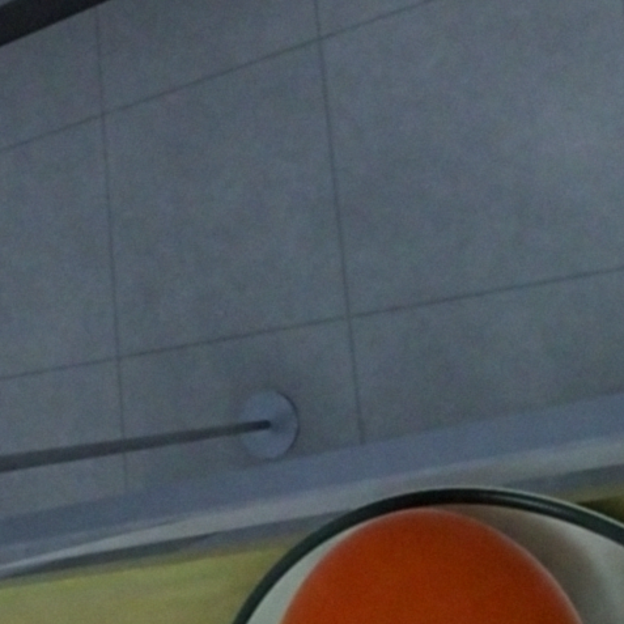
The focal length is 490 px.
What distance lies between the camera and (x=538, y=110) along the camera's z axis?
0.842 metres

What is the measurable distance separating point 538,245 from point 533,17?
0.431 metres

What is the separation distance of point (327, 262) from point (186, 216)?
38.3 centimetres

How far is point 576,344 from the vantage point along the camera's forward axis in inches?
29.58

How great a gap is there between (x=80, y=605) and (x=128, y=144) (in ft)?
4.283

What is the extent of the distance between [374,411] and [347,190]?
454mm

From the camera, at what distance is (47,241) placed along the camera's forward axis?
1488 mm

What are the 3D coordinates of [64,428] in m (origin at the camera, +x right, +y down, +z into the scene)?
(-0.538, 0.293, 1.382)

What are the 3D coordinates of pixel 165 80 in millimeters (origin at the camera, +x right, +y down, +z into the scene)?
(-288, -531, 1341)

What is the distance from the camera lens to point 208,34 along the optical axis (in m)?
1.287

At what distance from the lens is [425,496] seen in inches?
4.83

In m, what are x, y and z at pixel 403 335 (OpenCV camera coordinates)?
(0.197, 0.049, 0.932)

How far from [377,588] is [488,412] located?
0.810 m

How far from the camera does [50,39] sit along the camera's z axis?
1.569 m

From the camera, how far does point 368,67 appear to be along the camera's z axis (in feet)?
3.440

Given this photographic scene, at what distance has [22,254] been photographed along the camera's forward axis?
1.530 m

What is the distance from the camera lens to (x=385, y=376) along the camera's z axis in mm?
942
